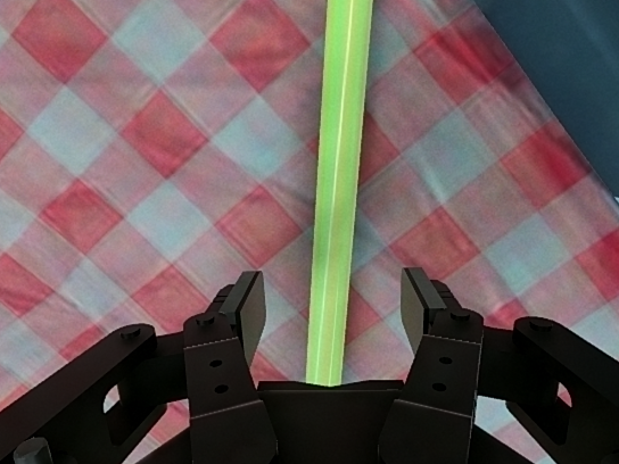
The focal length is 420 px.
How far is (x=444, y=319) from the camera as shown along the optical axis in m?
0.11

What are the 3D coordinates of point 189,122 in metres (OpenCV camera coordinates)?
(-0.055, -0.050, 0.194)

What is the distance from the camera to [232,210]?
0.669 ft

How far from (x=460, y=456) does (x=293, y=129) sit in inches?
6.26

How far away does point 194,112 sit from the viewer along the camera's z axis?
0.19 meters

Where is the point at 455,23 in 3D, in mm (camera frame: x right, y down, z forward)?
(61, -87, 176)

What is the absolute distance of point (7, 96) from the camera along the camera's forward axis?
0.20m

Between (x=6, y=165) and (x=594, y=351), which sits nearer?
(x=594, y=351)

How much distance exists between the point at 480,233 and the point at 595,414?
0.13 meters

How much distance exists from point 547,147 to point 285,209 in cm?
12.3

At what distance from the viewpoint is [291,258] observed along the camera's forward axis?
209 mm

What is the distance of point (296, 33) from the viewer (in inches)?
7.13

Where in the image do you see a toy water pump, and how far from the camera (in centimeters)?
(356,6), 15.8 centimeters

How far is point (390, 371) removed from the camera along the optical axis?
0.22m

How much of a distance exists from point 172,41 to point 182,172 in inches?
2.24

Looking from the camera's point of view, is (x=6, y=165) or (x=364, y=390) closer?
(x=364, y=390)

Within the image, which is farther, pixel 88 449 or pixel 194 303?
pixel 194 303

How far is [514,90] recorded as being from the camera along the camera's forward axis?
0.595ft
